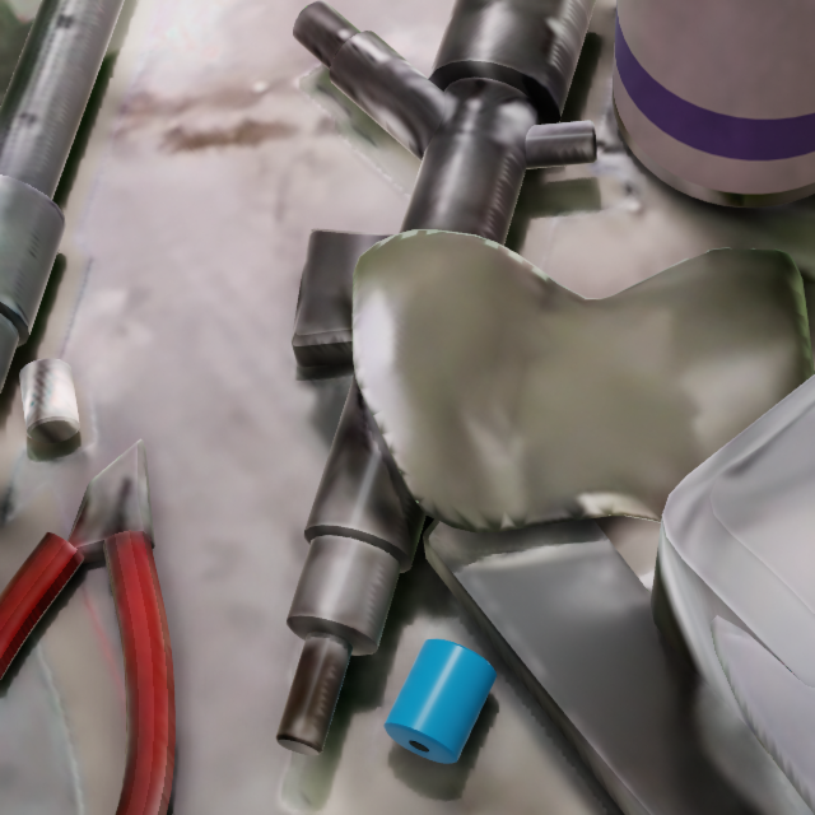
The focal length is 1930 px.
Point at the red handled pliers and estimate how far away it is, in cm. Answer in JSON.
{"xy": [99, 530], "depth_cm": 42.4}
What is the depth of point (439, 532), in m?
0.412
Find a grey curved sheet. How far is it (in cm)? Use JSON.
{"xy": [452, 369], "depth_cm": 40.6}
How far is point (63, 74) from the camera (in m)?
0.461
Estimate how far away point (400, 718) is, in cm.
39.0
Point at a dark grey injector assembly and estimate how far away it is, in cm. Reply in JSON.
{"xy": [517, 56], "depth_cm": 44.2}
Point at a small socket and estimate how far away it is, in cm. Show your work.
Location: (42, 403)
Edges: (43, 359), (55, 443)
Apparent size = √((55 - 43)² + (443 - 359)²) = 85 px
Real size ≈ 1.9 cm
Distance from the camera = focal length · real size / apparent size = 1930 · 1.9 / 85 = 43.1 cm
